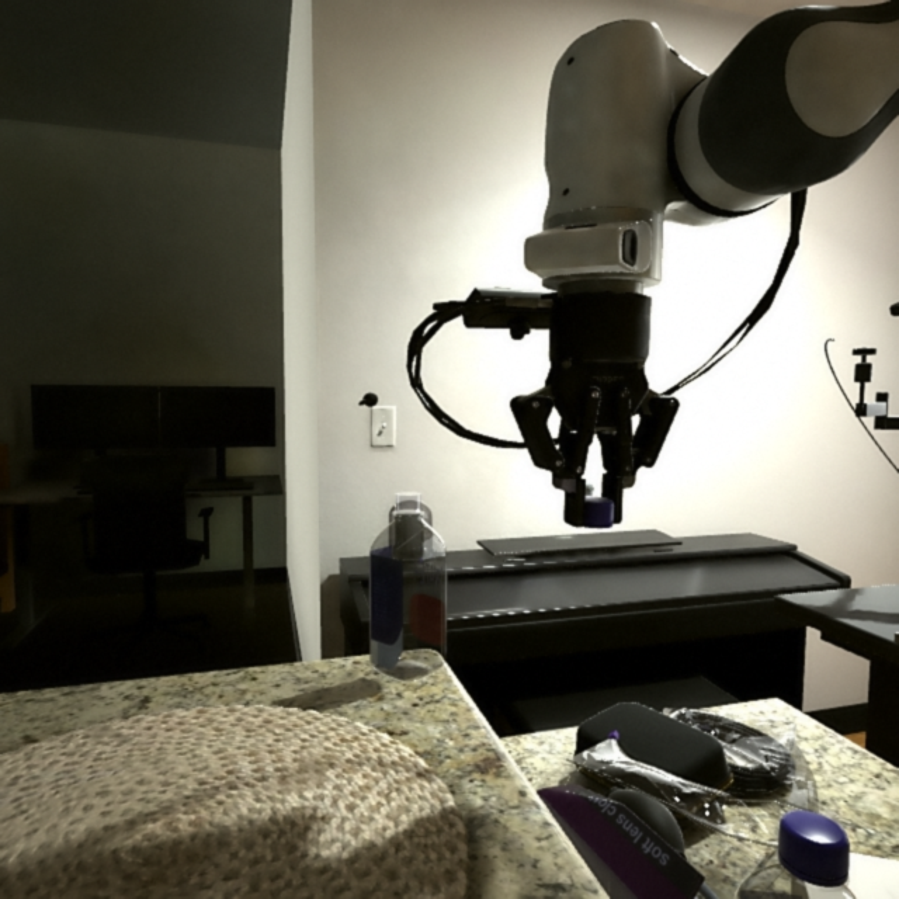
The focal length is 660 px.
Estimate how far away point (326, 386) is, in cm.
181.8
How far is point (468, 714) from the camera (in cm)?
57.2
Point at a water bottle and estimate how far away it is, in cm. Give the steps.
Position in the image: (406, 624)
Endpoints: (408, 491), (408, 682)
Size in the image = 682 - 491 = 191 px
Actual size ~ 18.1 cm
Distance from the camera = focal length * actual size / size in the image = 660 * 18.1 / 191 = 62.5 cm
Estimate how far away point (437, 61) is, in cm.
183.2
